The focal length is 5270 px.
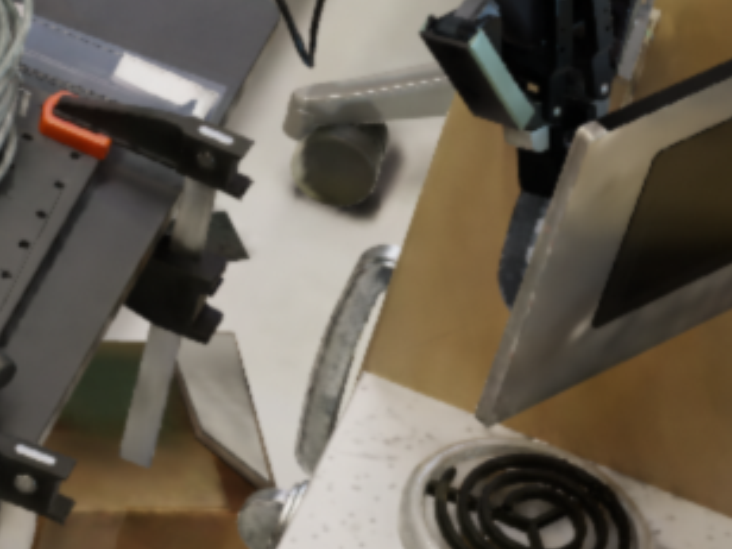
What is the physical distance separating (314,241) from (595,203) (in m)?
1.399

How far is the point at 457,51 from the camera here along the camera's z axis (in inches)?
89.40

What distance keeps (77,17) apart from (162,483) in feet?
2.154

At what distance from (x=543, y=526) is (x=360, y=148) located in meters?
1.045

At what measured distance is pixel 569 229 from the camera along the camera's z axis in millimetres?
2318

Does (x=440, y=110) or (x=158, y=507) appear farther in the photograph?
(x=440, y=110)

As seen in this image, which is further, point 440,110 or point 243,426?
point 440,110

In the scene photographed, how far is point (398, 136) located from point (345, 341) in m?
1.025

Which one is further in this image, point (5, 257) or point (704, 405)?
point (704, 405)

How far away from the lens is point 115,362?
3.354 m

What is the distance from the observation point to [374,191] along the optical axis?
377.0 centimetres

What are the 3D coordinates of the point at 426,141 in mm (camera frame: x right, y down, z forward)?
(44, -97, 3828)

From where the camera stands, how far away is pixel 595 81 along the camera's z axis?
232.5 centimetres

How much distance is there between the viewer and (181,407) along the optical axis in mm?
3338

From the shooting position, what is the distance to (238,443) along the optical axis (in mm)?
3319

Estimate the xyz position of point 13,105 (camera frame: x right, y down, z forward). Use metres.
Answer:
(-0.170, -0.081, 2.541)

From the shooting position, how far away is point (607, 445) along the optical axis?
2.741 m
